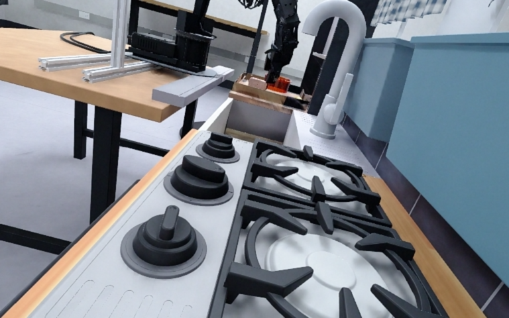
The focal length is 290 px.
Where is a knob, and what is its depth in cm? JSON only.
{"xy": [169, 239], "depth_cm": 15.9}
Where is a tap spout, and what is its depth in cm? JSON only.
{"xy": [355, 32], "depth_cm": 48.4}
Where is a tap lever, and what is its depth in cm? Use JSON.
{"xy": [333, 116], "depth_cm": 49.6}
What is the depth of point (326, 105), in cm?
53.0
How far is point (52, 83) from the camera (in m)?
0.500
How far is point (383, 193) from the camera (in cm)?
36.8
